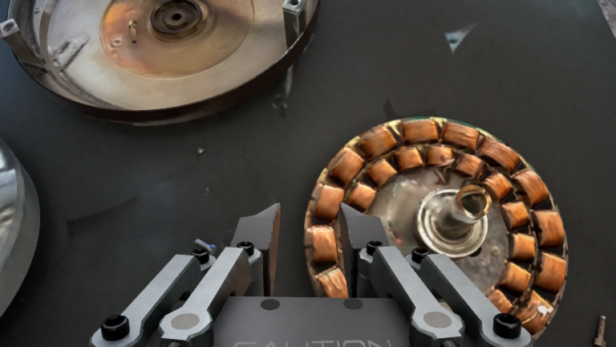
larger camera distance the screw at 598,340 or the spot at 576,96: spot at 576,96
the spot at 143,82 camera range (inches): 12.7
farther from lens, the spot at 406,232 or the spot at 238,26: spot at 238,26
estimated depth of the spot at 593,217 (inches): 12.5
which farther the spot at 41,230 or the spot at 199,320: spot at 41,230
